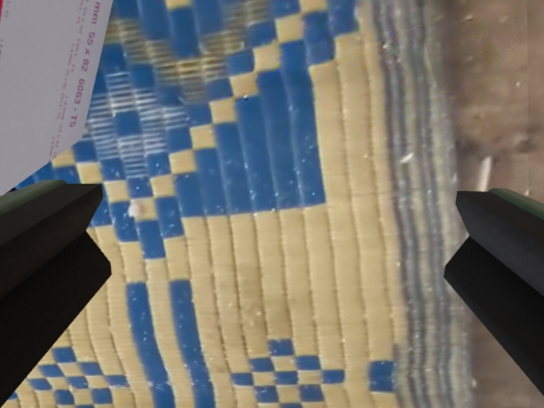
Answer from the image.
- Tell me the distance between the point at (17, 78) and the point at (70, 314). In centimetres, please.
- approximately 25 centimeters
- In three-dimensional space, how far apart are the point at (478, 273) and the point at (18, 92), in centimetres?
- approximately 29 centimeters
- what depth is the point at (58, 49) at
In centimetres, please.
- approximately 27 centimeters
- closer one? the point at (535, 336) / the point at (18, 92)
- the point at (535, 336)
